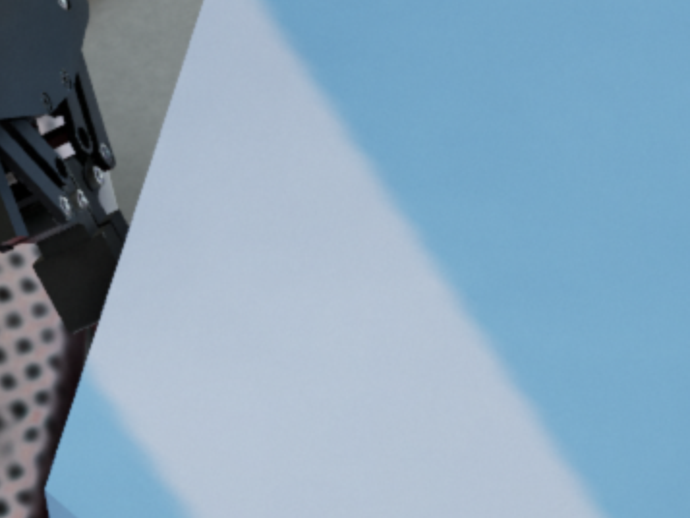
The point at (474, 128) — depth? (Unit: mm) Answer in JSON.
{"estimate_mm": 792}

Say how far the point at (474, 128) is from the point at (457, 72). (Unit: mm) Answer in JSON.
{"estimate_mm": 17}

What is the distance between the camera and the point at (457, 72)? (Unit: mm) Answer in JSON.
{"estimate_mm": 802}

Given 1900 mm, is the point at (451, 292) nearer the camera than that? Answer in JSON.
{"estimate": true}

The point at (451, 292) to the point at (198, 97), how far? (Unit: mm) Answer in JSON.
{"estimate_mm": 79}

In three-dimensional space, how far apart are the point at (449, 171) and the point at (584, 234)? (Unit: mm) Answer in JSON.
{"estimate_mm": 34}

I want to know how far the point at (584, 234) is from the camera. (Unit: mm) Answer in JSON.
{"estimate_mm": 771}

